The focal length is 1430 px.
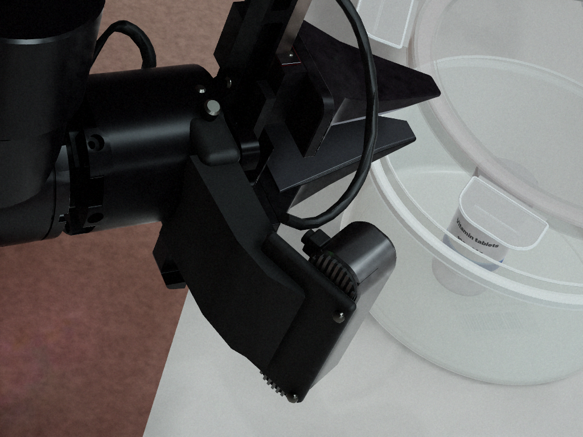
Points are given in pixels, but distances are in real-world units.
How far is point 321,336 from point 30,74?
13.4cm

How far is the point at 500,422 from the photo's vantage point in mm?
644

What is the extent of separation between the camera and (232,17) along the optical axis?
20.55 inches

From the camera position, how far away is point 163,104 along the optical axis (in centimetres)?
50.6

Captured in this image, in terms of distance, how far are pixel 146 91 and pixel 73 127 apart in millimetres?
29

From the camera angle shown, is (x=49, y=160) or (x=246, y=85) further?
(x=246, y=85)

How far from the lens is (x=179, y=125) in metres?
0.506

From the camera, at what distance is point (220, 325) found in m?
0.514

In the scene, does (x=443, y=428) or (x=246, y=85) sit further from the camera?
(x=443, y=428)

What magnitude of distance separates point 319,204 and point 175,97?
213 mm

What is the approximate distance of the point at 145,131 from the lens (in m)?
0.500

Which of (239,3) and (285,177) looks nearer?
(239,3)

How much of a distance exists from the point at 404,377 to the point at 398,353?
0.014 metres

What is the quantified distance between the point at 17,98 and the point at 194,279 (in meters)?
0.112

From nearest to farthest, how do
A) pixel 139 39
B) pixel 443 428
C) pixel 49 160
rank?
pixel 49 160 < pixel 139 39 < pixel 443 428

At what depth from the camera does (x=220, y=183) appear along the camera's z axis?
49.9 centimetres

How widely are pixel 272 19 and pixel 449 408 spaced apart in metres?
0.230

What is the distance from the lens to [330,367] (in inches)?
20.68

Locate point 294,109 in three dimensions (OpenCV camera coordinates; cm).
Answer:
(0.1, -4.0, 52.1)

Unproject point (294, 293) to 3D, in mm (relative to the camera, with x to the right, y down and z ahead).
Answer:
(1, 25, 480)

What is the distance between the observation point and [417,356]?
65.9 centimetres

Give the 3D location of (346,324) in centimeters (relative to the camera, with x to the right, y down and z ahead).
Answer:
(1.8, 3.6, 47.9)

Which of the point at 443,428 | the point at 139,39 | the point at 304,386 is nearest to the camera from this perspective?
the point at 304,386
